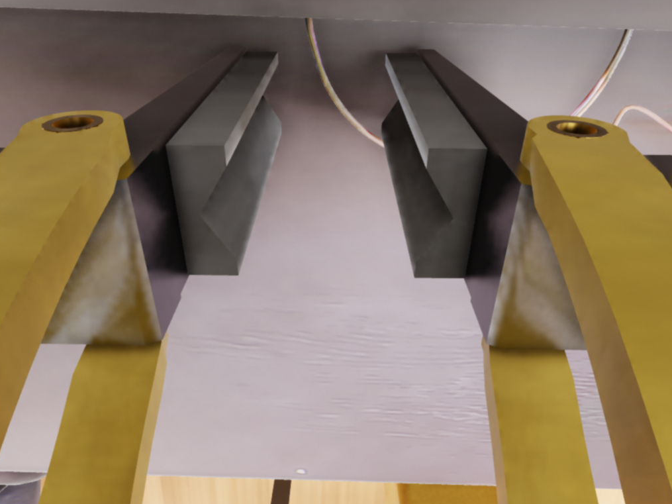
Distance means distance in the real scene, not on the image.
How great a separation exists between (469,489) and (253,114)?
0.673 m

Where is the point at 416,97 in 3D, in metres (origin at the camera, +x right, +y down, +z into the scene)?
(0.014, -0.027, 0.086)

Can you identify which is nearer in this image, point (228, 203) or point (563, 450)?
point (563, 450)

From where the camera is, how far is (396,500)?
2.221ft

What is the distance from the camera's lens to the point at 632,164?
4.4 centimetres

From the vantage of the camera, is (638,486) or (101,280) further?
(101,280)

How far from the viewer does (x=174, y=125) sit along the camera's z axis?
2.70 inches

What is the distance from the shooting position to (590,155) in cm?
4.6

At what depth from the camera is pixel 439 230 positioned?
71mm

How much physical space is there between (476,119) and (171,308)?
50 mm

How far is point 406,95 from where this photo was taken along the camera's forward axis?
3.43 inches

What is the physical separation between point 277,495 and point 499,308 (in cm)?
109.6

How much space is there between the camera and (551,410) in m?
0.055

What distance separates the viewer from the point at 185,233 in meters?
0.071

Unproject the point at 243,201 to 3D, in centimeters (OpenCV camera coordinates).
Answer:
(-1.6, -0.9, 8.5)

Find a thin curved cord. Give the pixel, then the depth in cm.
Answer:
(309, 22), 12.6 cm

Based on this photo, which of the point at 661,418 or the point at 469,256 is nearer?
the point at 661,418

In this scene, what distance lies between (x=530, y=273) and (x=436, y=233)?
0.057ft
